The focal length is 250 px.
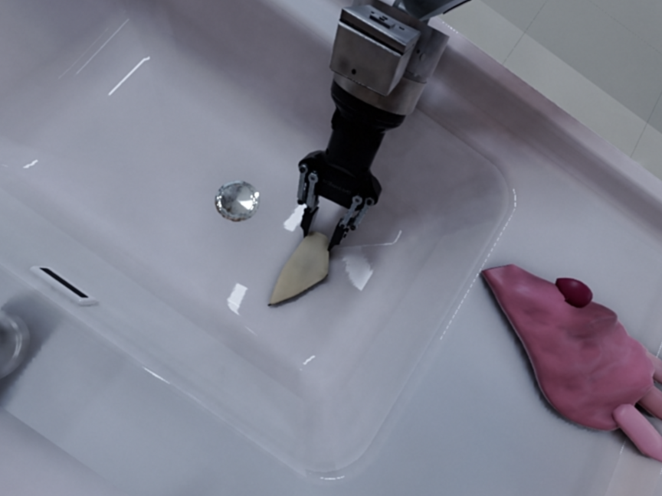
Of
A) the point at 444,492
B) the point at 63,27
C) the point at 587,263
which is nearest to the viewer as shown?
the point at 444,492

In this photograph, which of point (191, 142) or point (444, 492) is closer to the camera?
point (444, 492)

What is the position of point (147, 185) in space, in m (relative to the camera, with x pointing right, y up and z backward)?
(-0.251, 0.085, -0.379)

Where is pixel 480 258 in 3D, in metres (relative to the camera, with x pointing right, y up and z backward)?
(0.147, -0.011, -0.232)

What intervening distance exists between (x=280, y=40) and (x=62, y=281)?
317mm

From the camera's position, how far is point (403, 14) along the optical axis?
0.158 m

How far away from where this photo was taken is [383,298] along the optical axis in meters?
0.338

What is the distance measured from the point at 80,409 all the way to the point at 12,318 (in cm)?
8.2

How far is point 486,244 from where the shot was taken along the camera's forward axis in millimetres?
236

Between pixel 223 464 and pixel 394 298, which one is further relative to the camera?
pixel 394 298

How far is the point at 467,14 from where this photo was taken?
4.193ft

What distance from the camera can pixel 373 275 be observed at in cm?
35.9

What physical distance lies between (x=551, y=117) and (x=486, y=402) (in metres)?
0.275

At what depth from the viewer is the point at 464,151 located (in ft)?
0.852

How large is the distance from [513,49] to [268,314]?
1.762 metres

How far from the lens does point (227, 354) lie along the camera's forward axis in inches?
11.04

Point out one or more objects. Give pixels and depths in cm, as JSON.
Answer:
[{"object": "pink glove", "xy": [567, 324], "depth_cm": 19.3}]

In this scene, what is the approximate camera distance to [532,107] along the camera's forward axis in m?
0.234
